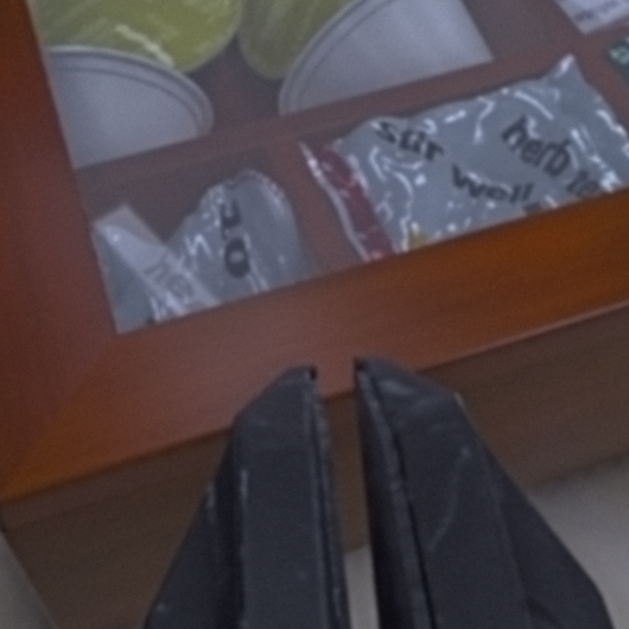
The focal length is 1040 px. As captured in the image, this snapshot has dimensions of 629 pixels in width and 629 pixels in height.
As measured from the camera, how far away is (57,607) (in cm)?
17.4

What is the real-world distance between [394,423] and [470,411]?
0.078 meters

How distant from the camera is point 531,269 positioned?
0.164 metres

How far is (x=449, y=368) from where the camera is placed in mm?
156

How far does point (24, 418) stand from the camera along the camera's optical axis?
150mm

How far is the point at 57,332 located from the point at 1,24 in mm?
79

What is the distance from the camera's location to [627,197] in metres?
0.172

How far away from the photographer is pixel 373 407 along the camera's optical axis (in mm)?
103

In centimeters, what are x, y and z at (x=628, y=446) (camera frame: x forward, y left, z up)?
(20.5, -6.1, -2.5)

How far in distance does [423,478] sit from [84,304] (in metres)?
0.088

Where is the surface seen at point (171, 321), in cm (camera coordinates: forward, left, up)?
(15.9, 2.2, -0.1)

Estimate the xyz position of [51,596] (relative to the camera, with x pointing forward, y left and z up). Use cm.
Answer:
(17.0, 4.2, -4.5)

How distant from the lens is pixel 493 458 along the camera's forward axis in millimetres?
99

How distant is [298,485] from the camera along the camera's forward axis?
0.088 metres

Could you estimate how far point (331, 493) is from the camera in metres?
0.089

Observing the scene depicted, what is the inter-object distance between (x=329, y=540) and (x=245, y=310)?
80mm
